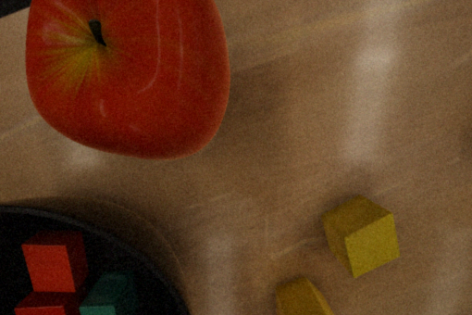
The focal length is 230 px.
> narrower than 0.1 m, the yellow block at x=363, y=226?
Yes.
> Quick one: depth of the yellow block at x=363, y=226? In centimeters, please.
14.2 cm.
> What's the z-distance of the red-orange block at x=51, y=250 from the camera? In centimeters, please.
14.9 cm.
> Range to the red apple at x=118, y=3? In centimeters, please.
6.7 cm.
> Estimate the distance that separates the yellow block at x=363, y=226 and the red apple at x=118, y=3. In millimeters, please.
165 mm.
